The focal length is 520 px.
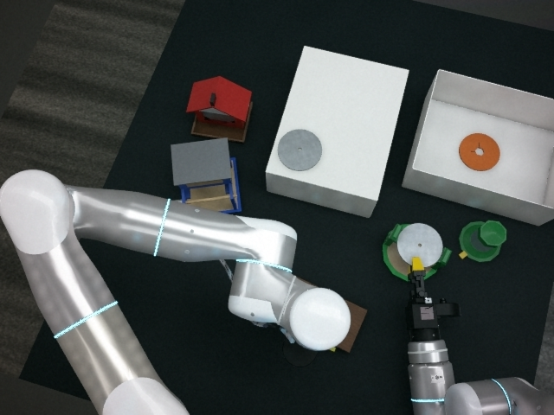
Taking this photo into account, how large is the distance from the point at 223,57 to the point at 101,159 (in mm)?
460

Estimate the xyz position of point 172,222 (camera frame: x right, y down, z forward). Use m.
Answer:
(-0.173, 0.025, 0.870)

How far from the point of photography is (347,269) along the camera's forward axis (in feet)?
4.443

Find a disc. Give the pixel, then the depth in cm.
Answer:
(435, 247), 126.8 cm

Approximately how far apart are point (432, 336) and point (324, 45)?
0.876m

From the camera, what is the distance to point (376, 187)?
1262 mm

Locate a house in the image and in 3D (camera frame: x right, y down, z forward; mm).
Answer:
[230,95], at (-121, -292, 1364)

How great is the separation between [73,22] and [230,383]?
1157mm

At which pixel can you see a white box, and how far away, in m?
[357,129], 1.306 m

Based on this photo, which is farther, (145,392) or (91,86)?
(91,86)

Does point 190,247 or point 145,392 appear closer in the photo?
point 145,392

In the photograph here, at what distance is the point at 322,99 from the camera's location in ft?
4.368

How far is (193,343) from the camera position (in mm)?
1311

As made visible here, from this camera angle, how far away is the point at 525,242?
136.2cm

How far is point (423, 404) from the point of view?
45.15 inches

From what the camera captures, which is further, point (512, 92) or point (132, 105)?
point (132, 105)

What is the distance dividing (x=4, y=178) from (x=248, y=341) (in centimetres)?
81.1

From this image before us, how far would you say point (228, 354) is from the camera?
1.302 m

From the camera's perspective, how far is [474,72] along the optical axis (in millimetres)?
1504

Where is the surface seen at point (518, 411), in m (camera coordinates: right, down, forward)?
(0.469, 0.398, 1.019)

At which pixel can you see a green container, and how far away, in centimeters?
(476, 240), 130.8 centimeters
